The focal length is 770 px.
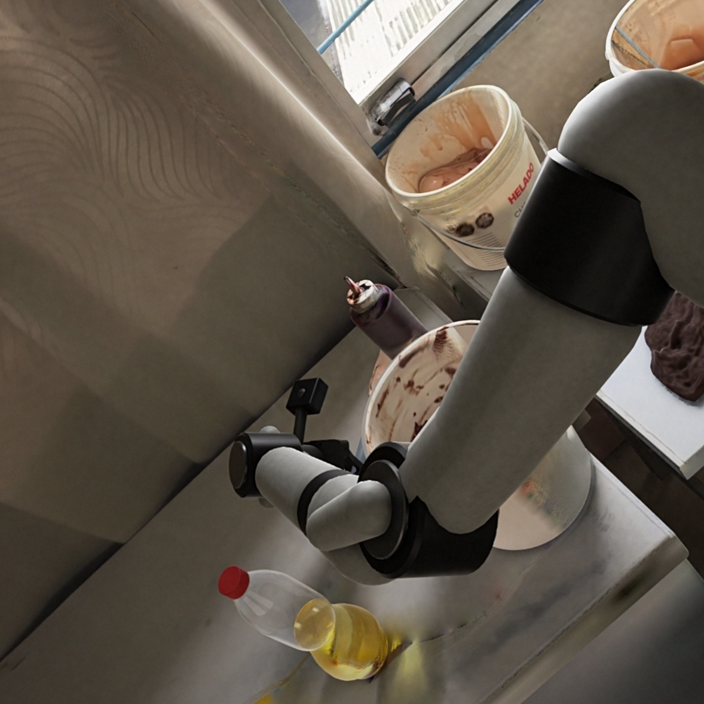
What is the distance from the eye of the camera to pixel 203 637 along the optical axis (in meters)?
1.04

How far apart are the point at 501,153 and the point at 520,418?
629mm

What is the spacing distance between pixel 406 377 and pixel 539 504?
197 mm

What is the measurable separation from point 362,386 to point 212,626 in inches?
15.42

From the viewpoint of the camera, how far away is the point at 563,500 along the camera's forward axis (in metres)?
0.79

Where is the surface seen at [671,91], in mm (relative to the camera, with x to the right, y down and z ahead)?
(144, -117, 343)

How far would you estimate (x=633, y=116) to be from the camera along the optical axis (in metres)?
0.34

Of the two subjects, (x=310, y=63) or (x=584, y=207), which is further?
(x=310, y=63)

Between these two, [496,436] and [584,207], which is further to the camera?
[496,436]

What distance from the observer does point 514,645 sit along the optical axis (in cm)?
79.0

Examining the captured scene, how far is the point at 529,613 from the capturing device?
80.0cm

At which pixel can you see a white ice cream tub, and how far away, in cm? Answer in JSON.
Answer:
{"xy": [475, 196], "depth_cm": 98.7}

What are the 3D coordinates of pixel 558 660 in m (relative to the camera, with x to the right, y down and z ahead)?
(0.212, 0.316, 0.790)

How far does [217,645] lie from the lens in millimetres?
1022

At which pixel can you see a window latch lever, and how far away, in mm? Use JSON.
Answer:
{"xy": [407, 103], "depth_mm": 1071}

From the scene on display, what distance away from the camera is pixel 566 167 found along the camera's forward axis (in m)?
0.36

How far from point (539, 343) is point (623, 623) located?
0.57 m

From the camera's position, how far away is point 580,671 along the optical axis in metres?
0.85

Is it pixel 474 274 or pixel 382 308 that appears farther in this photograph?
pixel 474 274
